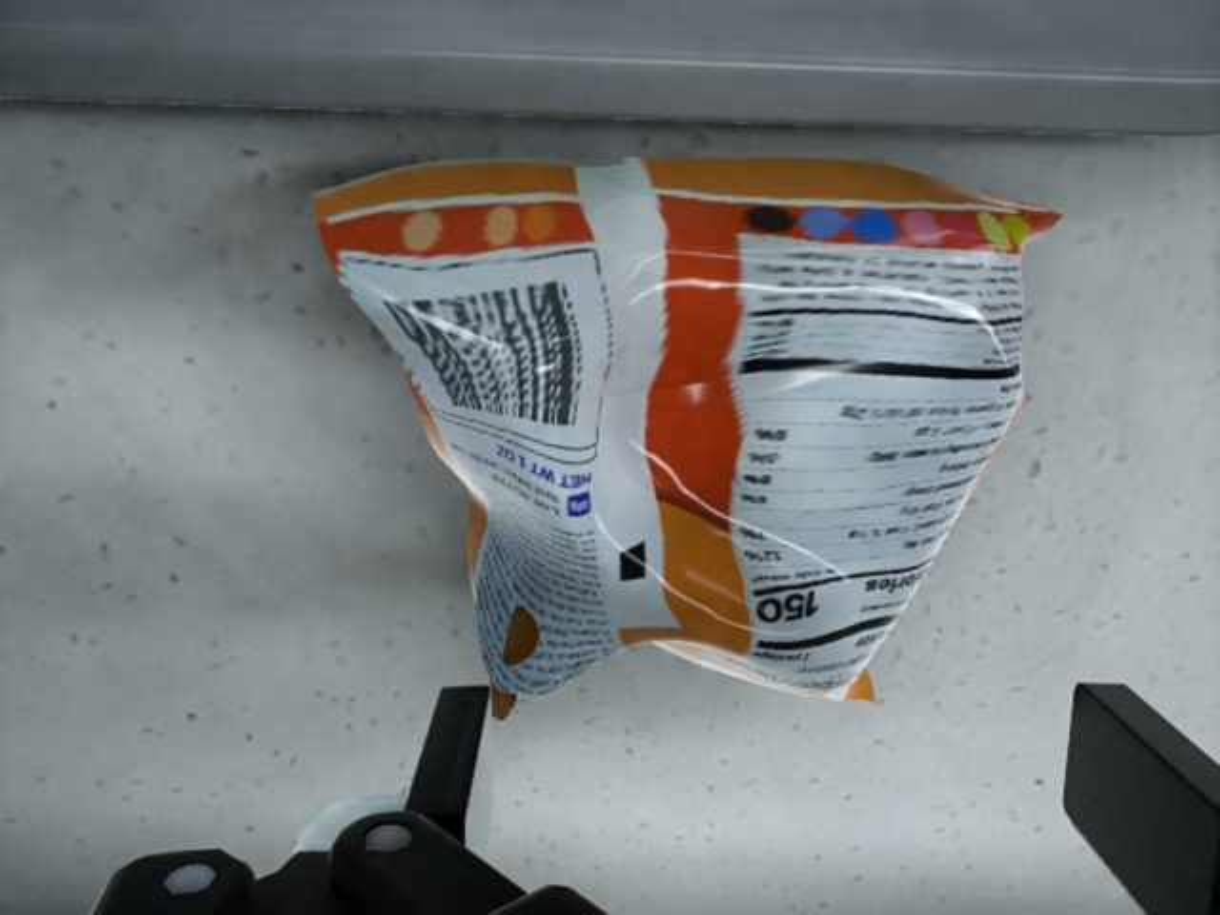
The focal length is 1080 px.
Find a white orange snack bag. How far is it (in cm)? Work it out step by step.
Position in the image: (702, 487)
Opposite edges: (688, 158), (688, 659)
Span in the image = 659 - 158 = 501 px
Real span ~ 8.9 cm
Distance from the camera = focal length * real span / span in the image = 1080 * 8.9 / 501 = 19.2 cm
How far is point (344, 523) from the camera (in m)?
0.25
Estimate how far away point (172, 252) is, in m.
0.21
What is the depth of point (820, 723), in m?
0.29
